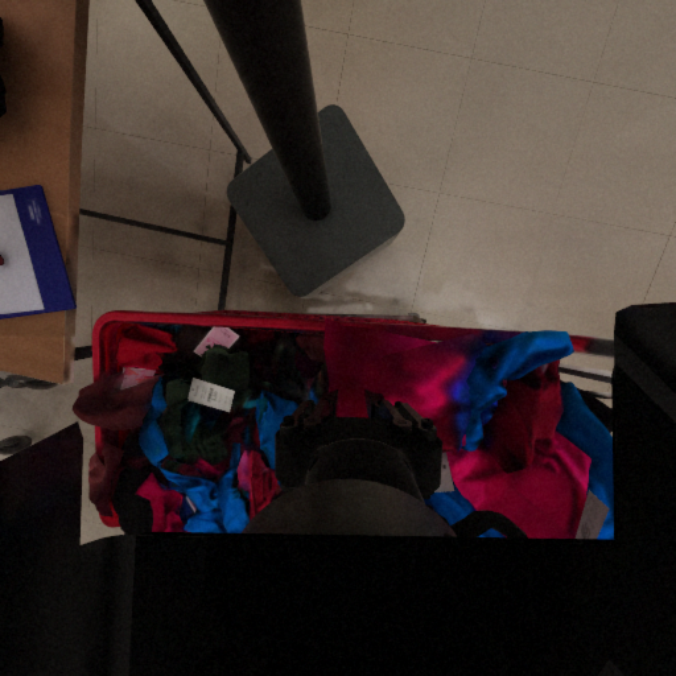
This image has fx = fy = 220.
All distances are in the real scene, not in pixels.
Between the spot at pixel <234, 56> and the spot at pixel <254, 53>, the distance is 0.042 metres.
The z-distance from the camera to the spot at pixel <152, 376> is 0.427 metres.
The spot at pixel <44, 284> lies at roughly 0.427 metres from the camera.
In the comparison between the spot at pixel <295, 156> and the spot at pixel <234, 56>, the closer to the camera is the spot at pixel <234, 56>.
